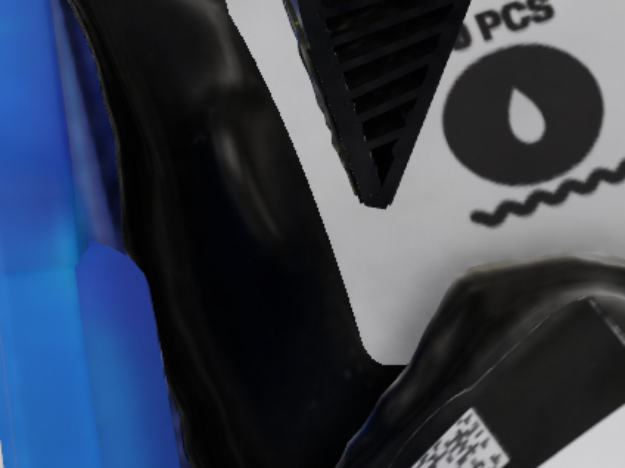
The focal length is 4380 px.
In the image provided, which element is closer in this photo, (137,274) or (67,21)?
(137,274)

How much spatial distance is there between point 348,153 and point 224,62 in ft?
0.212

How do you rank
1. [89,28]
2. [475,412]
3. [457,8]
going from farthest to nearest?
[89,28], [475,412], [457,8]

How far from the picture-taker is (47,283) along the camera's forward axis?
51.5 centimetres

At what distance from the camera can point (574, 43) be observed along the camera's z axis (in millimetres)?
580

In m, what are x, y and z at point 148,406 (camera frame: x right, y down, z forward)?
(-0.019, 0.020, 0.495)

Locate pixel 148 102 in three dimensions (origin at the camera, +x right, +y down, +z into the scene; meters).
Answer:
(-0.021, -0.017, 0.570)

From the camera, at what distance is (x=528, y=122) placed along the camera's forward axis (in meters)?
0.576

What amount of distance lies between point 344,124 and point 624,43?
3.62 inches

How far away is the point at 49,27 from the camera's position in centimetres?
54.4

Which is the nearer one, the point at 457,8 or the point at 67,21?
the point at 457,8

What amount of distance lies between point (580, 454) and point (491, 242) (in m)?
0.066

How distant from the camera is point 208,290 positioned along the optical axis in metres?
0.565

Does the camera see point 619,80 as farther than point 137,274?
Yes

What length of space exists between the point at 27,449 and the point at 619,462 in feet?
0.227

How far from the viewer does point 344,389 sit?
0.563 m

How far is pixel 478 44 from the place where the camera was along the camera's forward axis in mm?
575

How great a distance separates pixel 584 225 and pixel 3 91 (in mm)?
87

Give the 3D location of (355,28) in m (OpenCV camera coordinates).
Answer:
(0.005, -0.023, 0.493)

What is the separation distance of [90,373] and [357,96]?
44 millimetres

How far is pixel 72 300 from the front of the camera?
512mm

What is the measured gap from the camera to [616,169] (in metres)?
0.579

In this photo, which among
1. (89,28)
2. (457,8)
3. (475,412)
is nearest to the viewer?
(457,8)
